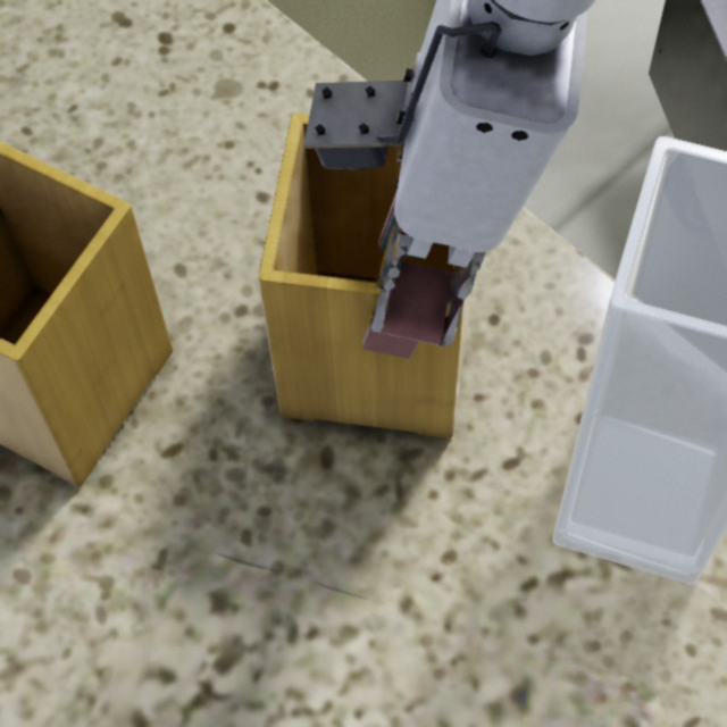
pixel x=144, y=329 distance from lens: 0.734 metres
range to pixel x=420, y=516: 0.740 metres
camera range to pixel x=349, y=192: 0.720 metres
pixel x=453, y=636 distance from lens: 0.713 metres
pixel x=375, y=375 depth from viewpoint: 0.706 metres
